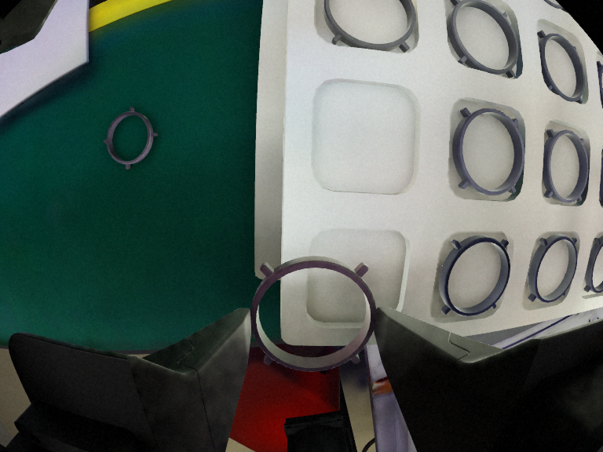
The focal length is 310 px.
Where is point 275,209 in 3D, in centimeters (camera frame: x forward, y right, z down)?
(21.3, -1.8, -1.1)

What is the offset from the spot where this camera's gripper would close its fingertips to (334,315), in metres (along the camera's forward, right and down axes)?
(0.046, 0.014, 0.011)

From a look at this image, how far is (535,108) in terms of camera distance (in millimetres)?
131

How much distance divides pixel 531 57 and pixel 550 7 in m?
0.055

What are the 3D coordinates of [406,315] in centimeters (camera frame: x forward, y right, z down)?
(9.4, 3.4, 2.9)

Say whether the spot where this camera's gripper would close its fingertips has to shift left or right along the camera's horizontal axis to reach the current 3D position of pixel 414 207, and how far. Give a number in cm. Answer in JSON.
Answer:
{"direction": "right", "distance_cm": 5.1}

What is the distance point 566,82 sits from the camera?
13.3cm

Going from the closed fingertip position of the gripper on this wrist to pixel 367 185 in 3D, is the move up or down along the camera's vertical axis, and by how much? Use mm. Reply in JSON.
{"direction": "up", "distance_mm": 55}

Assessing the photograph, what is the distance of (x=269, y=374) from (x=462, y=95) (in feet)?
2.013

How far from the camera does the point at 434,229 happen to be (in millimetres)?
142

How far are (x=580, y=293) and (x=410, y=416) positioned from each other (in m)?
0.192

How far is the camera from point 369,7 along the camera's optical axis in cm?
12.5

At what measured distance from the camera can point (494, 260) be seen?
153mm

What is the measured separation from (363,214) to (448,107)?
6.9 centimetres

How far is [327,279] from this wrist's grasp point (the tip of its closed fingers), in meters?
0.044

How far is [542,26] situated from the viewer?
0.413 ft

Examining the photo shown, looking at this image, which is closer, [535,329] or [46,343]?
[46,343]

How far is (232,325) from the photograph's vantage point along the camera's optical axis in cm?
8.5

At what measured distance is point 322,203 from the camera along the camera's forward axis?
137 millimetres

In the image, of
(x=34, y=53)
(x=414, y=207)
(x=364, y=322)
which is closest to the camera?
(x=364, y=322)

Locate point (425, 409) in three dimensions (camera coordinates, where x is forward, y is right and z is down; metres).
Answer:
(0.067, 0.033, 0.048)

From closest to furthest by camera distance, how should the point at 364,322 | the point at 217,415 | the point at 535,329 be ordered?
the point at 217,415, the point at 364,322, the point at 535,329

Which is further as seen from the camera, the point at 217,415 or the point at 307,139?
the point at 307,139

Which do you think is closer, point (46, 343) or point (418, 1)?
point (46, 343)

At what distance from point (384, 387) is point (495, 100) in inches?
16.97

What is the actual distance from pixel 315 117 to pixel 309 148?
0.017 meters

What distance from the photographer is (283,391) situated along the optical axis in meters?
0.600
